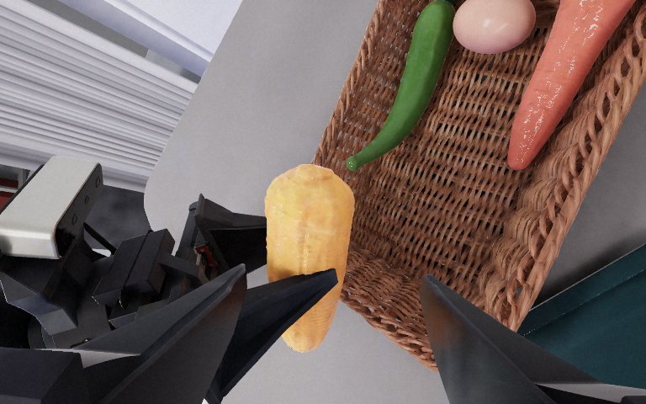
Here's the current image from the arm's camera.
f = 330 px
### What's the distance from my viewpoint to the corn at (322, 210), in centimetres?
15.6

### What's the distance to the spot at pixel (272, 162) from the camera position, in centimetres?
44.5

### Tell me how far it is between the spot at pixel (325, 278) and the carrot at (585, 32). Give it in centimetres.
19.9

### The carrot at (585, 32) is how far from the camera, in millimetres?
188

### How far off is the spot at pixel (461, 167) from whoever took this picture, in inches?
10.6

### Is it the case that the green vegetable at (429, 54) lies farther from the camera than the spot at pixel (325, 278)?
Yes

